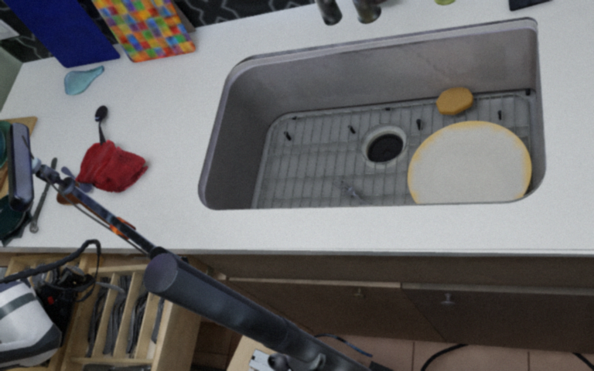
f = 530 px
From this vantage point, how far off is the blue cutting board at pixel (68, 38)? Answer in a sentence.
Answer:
It's 1.56 m away.
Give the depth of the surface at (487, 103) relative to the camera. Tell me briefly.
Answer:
1.30 m or so.
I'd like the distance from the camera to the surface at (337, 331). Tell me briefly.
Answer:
Estimated at 1.81 m.
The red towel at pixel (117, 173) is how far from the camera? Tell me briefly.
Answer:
1.28 m, roughly.
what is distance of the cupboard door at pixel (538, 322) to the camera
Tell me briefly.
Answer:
Roughly 1.29 m from the viewpoint.
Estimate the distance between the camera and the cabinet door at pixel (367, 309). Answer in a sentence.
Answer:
That's 1.44 m.
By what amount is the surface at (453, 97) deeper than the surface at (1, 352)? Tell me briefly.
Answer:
About 0.34 m further away.
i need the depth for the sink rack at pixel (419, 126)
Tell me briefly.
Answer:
1.33 m.
